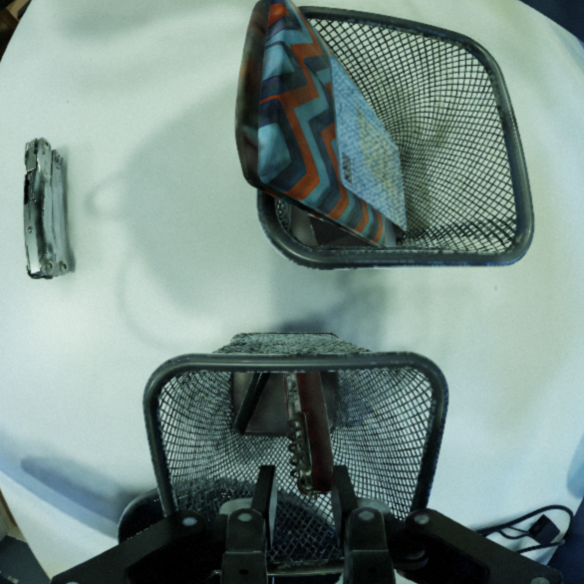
How far from the camera would you say the light blue rectangle at pixel (375, 146) is (inches)? Format: JSON Answer: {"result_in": 5.1}
How much more distant from the viewpoint is the spot at pixel (18, 505) than the gray pen holder at pixel (249, 359) (inches)? Format: JSON Answer: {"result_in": 4.0}
I'd like the distance from the camera to the spot at pixel (15, 100). Report lengths in inches. Format: JSON Answer: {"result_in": 6.6}
Could you check if the silver folded multitool at pixel (42, 168) is closer to the camera than 4 inches? Format: JSON Answer: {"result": false}
Which is the more distant of the spot at pixel (149, 480) and the spot at pixel (200, 563)? Format: JSON Answer: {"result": "spot at pixel (149, 480)"}
Camera-to-spot at pixel (91, 446) range (inches)? Format: JSON Answer: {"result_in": 7.5}
What's the camera depth reading for the spot at pixel (213, 266) (inches)? Format: JSON Answer: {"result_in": 7.5}
